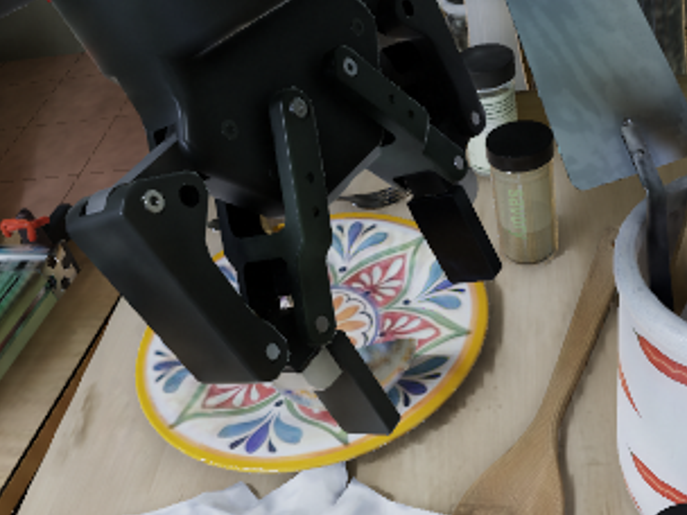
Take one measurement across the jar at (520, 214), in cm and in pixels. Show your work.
Actual size ≈ 4.6 cm
Edges: (495, 217), (555, 212)
Size in the image = √((555 - 495)² + (217 - 212)²) = 60 px
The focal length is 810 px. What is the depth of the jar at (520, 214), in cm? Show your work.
Distance = focal length · actual size / size in the image = 810 · 4.6 / 60 = 62.1 cm
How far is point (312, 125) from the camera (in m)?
0.21
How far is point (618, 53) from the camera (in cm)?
39.5
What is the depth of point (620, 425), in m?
0.45
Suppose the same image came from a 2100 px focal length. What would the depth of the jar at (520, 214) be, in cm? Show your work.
Distance = focal length · actual size / size in the image = 2100 · 4.6 / 60 = 161.0 cm
